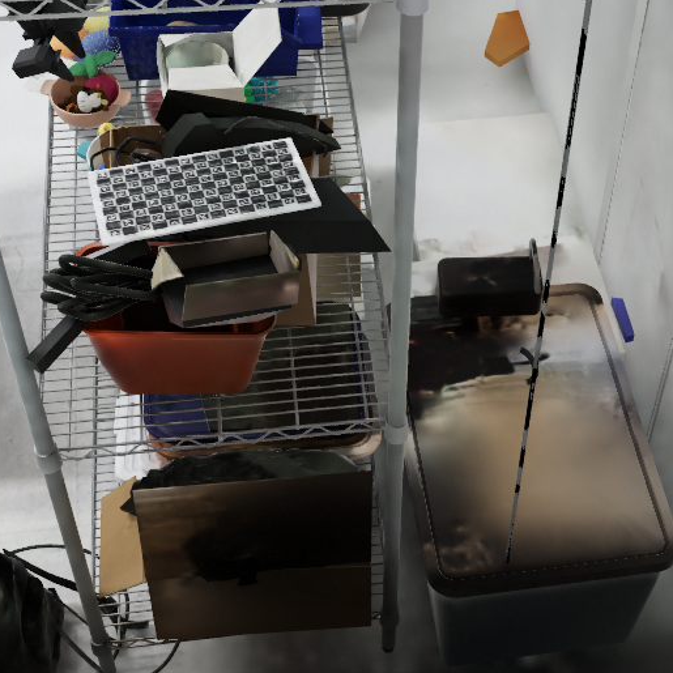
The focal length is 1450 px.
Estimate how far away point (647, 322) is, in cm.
296.0
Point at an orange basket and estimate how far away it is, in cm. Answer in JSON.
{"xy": [150, 306], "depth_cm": 202.0}
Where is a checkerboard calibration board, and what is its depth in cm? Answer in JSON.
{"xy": [248, 180], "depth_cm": 203.3}
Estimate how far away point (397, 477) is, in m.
2.248
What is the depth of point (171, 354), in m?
2.030
